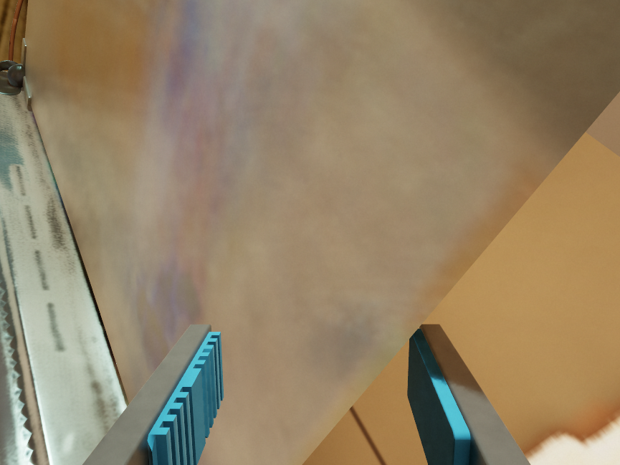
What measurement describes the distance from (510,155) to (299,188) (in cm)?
6.5

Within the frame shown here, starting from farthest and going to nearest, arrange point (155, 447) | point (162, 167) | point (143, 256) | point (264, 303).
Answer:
point (143, 256)
point (162, 167)
point (264, 303)
point (155, 447)

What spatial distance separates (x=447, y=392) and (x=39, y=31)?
47.4cm

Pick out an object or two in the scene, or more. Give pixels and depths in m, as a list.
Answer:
- reddish-brown cord (12, 36): 0.635 m

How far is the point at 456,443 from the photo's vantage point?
84 millimetres

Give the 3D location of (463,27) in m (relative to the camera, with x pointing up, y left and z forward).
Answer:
(0.040, -0.030, 0.087)

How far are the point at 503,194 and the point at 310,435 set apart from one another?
0.313ft

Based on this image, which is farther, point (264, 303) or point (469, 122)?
point (264, 303)

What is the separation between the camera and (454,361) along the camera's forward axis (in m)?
0.108

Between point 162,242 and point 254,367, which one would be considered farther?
point 162,242

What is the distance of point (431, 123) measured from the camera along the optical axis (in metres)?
0.095

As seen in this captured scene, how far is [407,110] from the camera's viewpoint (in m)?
0.099

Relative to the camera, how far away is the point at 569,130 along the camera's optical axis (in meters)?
0.073

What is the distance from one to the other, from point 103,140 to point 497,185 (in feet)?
0.879

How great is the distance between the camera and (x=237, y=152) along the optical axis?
0.160 m

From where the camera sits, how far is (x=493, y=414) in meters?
0.088

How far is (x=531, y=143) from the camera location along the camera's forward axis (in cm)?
7.8

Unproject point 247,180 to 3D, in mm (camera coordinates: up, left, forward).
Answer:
(18, 21, 156)
